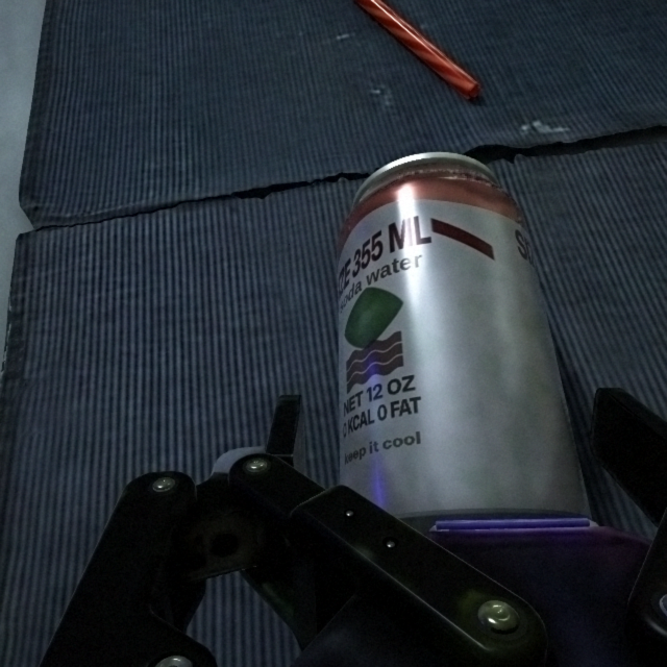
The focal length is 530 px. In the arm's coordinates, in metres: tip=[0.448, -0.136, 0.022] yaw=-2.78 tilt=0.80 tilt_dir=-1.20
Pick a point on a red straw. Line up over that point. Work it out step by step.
Red straw: at (377, 11)
Going straight down, the gripper lands at: (430, 422)
Gap right in the image ≈ -0.005 m
Gap up in the image ≈ 0.237 m
Image right, in the arm's axes = (cos(yaw), sin(yaw)) = (cos(-2.78), sin(-2.78)) = (-0.935, -0.354)
Image up, in the arm's axes = (-sin(yaw), cos(yaw)) = (0.354, -0.935)
Move = gap right × image right + gap up × image up = -0.005 × (-0.935, -0.354) + 0.237 × (0.354, -0.935) = (0.089, -0.220) m
Goal = tip + move = (0.448, -0.136) + (0.089, -0.220) = (0.537, -0.356) m
Distance to move = √(0.089² + (-0.220)²) = 0.237 m
Lined up already (within 0.02 m)? 0.237 ≥ 0.02, so no
